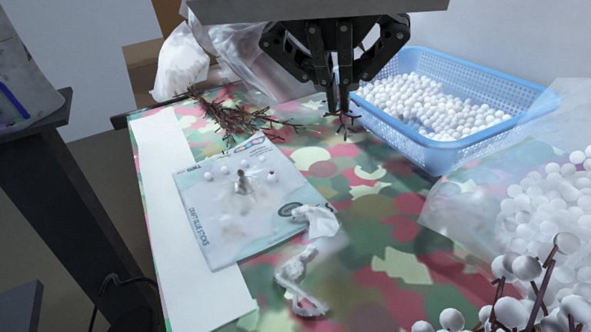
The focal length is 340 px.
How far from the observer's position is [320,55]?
0.294 meters

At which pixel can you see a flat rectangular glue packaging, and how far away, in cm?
[222, 231], 37.0 cm

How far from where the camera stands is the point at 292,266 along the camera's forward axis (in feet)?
1.053

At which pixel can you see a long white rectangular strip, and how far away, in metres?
(205, 303), 0.309 metres

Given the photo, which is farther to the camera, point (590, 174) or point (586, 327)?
point (590, 174)

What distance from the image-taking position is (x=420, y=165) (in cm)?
41.4

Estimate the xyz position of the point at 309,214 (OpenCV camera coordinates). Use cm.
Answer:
(1.5, 5.2, 37.1)

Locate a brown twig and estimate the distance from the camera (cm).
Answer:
[340,109], 35.2 cm

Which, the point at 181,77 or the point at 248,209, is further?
the point at 181,77

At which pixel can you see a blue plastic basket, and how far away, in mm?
(434,158), 384 mm

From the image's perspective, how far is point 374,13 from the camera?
0.175 meters

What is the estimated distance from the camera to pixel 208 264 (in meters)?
0.341

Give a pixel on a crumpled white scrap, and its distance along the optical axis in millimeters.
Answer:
(288, 277), 315 millimeters

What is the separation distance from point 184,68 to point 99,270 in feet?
1.906

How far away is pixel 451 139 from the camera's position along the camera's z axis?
0.435m

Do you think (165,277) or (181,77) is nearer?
(165,277)

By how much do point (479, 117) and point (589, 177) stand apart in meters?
0.156

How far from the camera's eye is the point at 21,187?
71.0cm

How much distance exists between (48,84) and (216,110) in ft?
1.206

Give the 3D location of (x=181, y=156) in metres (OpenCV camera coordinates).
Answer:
(-0.172, -0.014, 0.518)

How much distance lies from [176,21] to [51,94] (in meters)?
0.465

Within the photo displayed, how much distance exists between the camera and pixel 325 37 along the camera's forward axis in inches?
11.26
